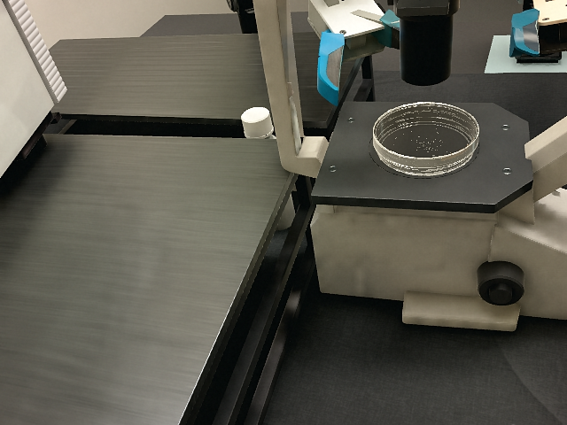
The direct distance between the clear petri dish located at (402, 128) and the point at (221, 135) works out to 51 cm.
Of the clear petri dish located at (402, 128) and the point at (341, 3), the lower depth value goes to the clear petri dish located at (402, 128).
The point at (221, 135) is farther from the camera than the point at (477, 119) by 42 cm.
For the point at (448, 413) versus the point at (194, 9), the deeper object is the point at (194, 9).
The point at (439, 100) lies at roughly 100 cm from the camera.
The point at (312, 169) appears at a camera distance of 62 cm.
